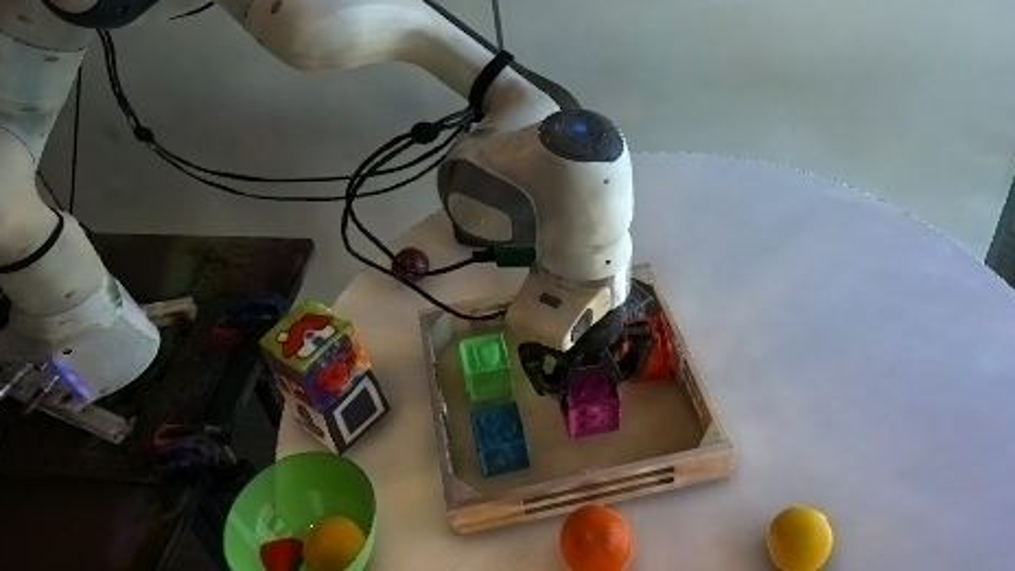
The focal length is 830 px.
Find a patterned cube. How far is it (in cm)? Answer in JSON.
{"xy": [359, 403], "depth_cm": 95.5}
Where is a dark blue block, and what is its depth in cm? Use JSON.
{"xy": [510, 445], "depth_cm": 88.9}
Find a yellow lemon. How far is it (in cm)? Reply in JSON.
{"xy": [792, 534], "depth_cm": 77.7}
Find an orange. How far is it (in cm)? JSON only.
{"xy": [609, 537], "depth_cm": 78.1}
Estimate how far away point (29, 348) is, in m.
1.050
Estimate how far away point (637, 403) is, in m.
0.961
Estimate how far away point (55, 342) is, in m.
1.032
